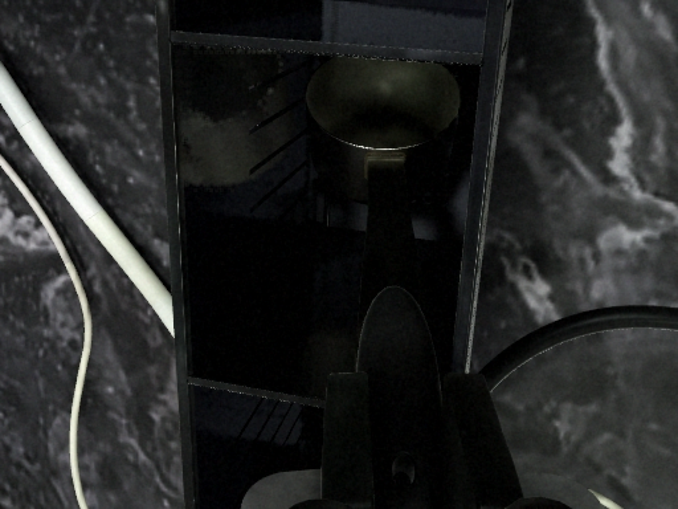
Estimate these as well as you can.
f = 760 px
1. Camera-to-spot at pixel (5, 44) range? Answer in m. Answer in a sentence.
The camera sees the spot at pixel (5, 44) at a depth of 0.274 m.
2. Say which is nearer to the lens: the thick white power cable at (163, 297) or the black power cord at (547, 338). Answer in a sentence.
Weighing the thick white power cable at (163, 297) against the black power cord at (547, 338) for camera distance, the nearer is the black power cord.
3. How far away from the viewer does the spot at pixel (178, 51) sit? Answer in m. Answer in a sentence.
The camera sees the spot at pixel (178, 51) at a depth of 0.139 m.
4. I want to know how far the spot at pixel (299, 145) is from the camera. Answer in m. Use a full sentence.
The camera's distance to the spot at pixel (299, 145) comes out to 0.222 m.
